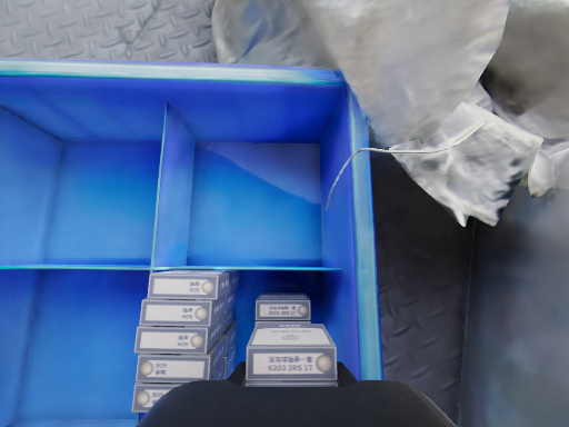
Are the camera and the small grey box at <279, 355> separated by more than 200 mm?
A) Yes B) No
B)
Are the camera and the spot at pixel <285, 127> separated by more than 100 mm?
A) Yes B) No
A)
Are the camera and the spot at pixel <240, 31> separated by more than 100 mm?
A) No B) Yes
B)
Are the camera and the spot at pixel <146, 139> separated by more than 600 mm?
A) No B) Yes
A)
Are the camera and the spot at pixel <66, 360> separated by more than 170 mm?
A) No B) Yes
B)
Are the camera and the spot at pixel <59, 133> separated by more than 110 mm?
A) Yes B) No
A)
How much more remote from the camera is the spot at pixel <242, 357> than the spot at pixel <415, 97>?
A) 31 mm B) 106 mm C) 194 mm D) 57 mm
B)
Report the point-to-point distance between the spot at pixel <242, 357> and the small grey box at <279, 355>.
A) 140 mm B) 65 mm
A)
